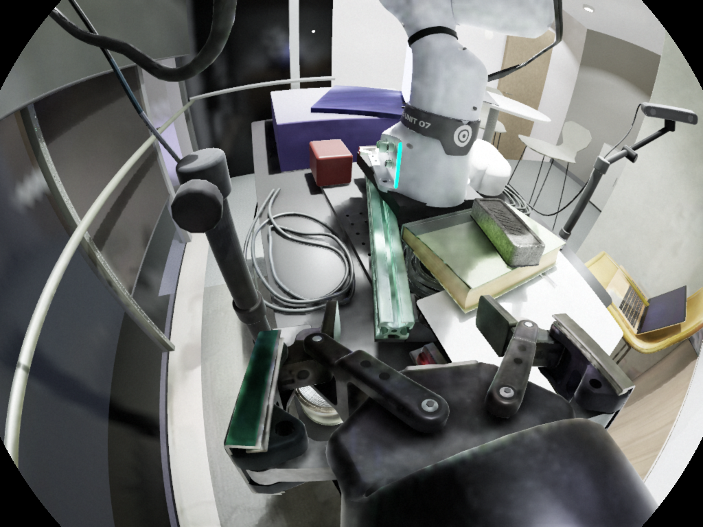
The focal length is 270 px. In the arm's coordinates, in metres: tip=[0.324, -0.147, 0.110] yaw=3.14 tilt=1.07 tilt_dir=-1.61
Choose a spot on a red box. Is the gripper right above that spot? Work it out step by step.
Red box: at (326, 156)
Where the gripper would land: (376, 381)
Offset right in the image ≈ -0.077 m
Offset up in the image ≈ 0.385 m
Image right, in the arm's axes = (cos(yaw), sin(yaw)) = (cos(3.14), sin(3.14)) = (-1.000, 0.002)
Image up, in the arm's axes = (-sin(yaw), cos(yaw)) = (-0.002, -1.000)
Move = offset right × image right + offset up × image up = -0.077 × (-1.000, 0.002) + 0.385 × (-0.002, -1.000) = (0.076, -0.385) m
Goal = tip + move = (0.324, -0.147) + (0.076, -0.385) = (0.400, -0.532) m
Length of the move = √(0.076² + (-0.385)²) = 0.392 m
Lined up (within 0.02 m)? 0.392 ≥ 0.02, so no
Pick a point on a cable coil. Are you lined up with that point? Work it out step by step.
Cable coil: at (336, 294)
Where the gripper would land: (376, 381)
Offset right in the image ≈ -0.046 m
Offset up in the image ≈ 0.112 m
Image right, in the arm's axes = (cos(yaw), sin(yaw)) = (cos(3.14), sin(3.14)) = (-1.000, 0.002)
Image up, in the arm's axes = (-sin(yaw), cos(yaw)) = (-0.002, -1.000)
Move = offset right × image right + offset up × image up = -0.046 × (-1.000, 0.002) + 0.112 × (-0.002, -1.000) = (0.046, -0.112) m
Goal = tip + move = (0.324, -0.147) + (0.046, -0.112) = (0.370, -0.259) m
Length of the move = √(0.046² + (-0.112)²) = 0.121 m
Lined up (within 0.02 m)? 0.121 ≥ 0.02, so no
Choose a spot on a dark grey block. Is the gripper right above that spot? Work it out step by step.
Dark grey block: at (513, 243)
Where the gripper would land: (376, 381)
Offset right in the image ≈ 0.147 m
Offset up in the image ≈ 0.099 m
Image right, in the arm's axes = (cos(yaw), sin(yaw)) = (cos(3.14), sin(3.14)) = (-1.000, 0.002)
Image up, in the arm's axes = (-sin(yaw), cos(yaw)) = (-0.002, -1.000)
Move = offset right × image right + offset up × image up = 0.147 × (-1.000, 0.002) + 0.099 × (-0.002, -1.000) = (-0.147, -0.099) m
Goal = tip + move = (0.324, -0.147) + (-0.147, -0.099) = (0.177, -0.246) m
Length of the move = √((-0.147)² + (-0.099)²) = 0.177 m
Lined up (within 0.02 m)? 0.177 ≥ 0.02, so no
